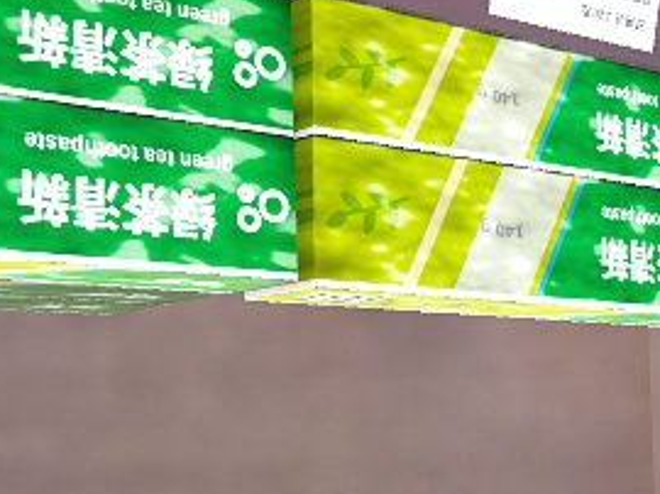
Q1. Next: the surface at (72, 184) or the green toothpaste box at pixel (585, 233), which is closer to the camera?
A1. The surface at (72, 184)

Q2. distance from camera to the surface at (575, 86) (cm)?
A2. 53.4 centimeters

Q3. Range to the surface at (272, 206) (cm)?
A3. 45.3 centimeters

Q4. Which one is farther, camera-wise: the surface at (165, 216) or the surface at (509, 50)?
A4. The surface at (509, 50)

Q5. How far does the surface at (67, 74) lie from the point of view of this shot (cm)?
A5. 41.8 centimeters

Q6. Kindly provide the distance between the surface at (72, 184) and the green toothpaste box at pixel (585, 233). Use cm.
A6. 20.0 centimeters

